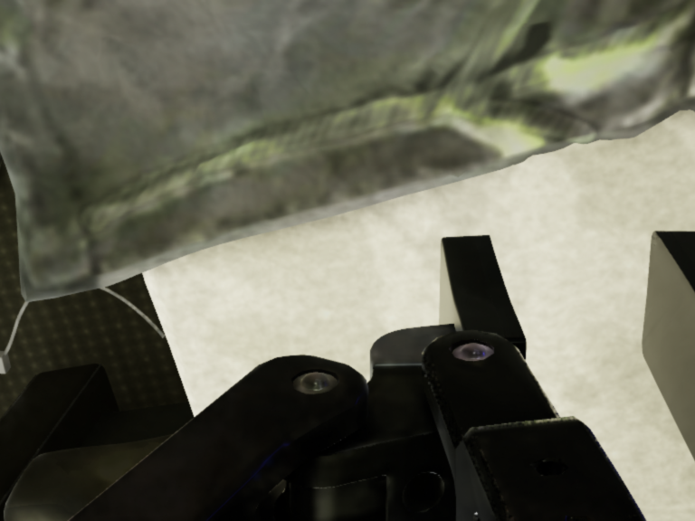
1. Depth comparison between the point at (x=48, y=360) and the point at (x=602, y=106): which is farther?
point at (x=48, y=360)
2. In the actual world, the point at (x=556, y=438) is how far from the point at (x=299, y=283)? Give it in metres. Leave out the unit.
0.229
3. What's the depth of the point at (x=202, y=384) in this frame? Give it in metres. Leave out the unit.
0.342
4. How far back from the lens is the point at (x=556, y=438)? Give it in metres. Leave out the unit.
0.100
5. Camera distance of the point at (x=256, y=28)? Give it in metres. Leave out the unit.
0.284
